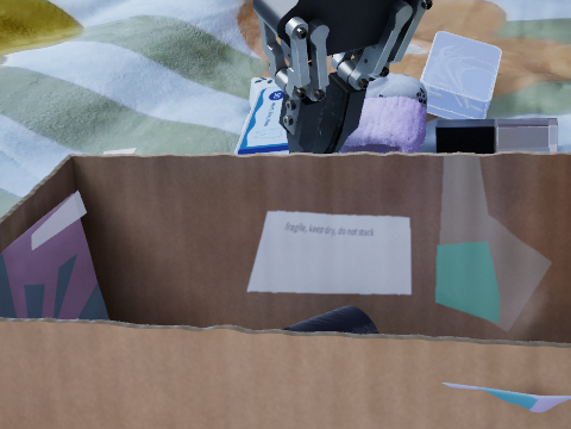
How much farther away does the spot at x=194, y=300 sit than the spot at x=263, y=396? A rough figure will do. 18 cm
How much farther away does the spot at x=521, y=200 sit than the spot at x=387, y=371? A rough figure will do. 14 cm
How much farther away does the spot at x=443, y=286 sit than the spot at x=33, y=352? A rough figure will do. 13 cm
